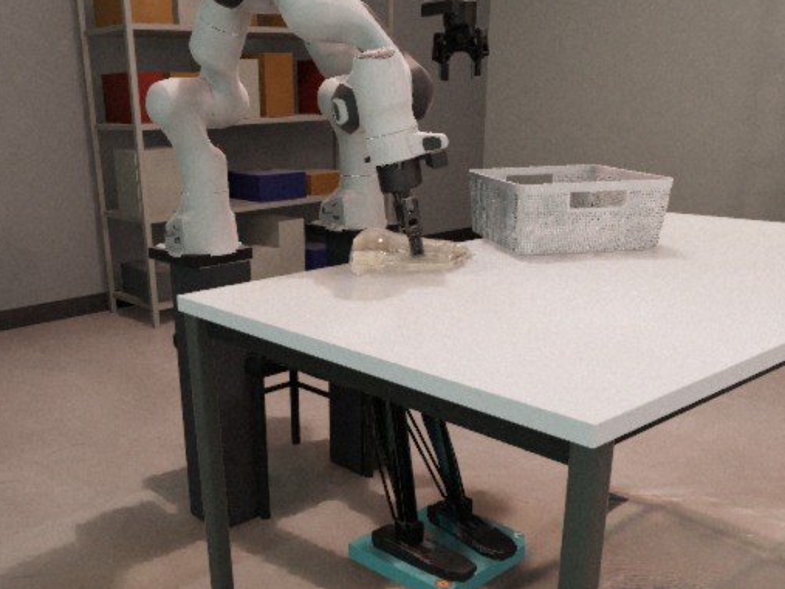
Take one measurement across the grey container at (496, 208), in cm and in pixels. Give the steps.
Physical size ≈ 39.5 cm
Edge pixels: (472, 213), (667, 206)
Size in pixels = √((667 - 472)² + (213 - 206)²) = 195 px
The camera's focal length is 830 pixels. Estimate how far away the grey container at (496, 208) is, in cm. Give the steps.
Distance from the camera = focal length · physical size / size in pixels = 830 · 39.5 / 195 = 168.1 cm
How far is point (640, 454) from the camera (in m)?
2.53
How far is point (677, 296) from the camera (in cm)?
122.8
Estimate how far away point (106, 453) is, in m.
2.67
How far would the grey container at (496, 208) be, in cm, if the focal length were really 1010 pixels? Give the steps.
Distance from the camera = focal length · physical size / size in pixels = 1010 · 39.5 / 195 = 204.6 cm
